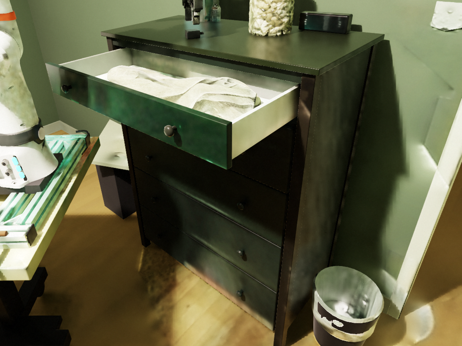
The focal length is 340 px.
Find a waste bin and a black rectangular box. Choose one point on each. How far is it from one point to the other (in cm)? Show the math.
Waste bin: pixel (358, 302), depth ~ 133.9 cm
Black rectangular box: pixel (308, 23), depth ~ 110.3 cm
Difference in the image plane ~ 104.7 cm
Depth difference = 133.9 - 110.3 = 23.6 cm
Distance = sqrt(difference in the image plane**2 + depth difference**2) = sqrt(104.7**2 + 23.6**2) = 107.3 cm
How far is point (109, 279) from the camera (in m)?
1.67
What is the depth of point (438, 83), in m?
1.00
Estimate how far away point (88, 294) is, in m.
1.60
